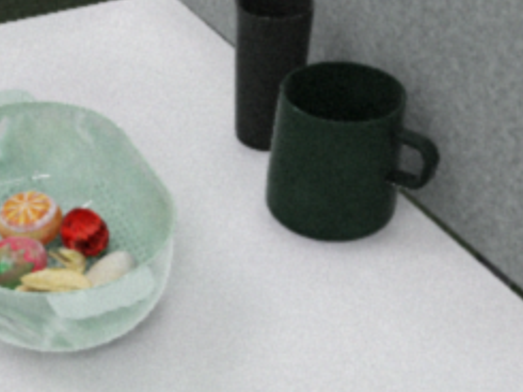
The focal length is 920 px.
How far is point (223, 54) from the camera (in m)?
1.099
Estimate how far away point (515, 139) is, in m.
0.728
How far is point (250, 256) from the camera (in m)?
0.809
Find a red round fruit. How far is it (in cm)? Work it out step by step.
Location: (90, 237)
Opposite edges: (62, 219), (107, 244)
Size in the image = √((107 - 62)² + (244 - 219)²) = 51 px
Actual size ≈ 4.4 cm
Depth = focal length × actual size / size in the image = 920 × 4.4 / 51 = 79.4 cm
